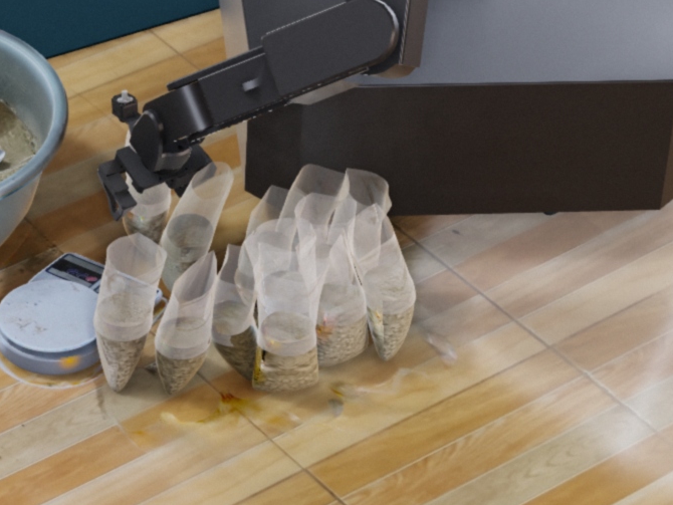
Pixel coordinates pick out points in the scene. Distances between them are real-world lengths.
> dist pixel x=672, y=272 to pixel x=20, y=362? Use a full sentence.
The segment joining pixel x=672, y=272 and pixel x=20, y=362 has a length of 0.86 metres.
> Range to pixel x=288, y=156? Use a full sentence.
Pixel x=288, y=156 lies at roughly 3.75 metres from the camera.
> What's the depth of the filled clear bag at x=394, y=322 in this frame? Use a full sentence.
Along the camera's viewing axis, the filled clear bag at x=394, y=322 is 3.62 metres out.
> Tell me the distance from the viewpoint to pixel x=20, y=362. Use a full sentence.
The camera sees pixel x=20, y=362 at a depth of 3.60 metres.
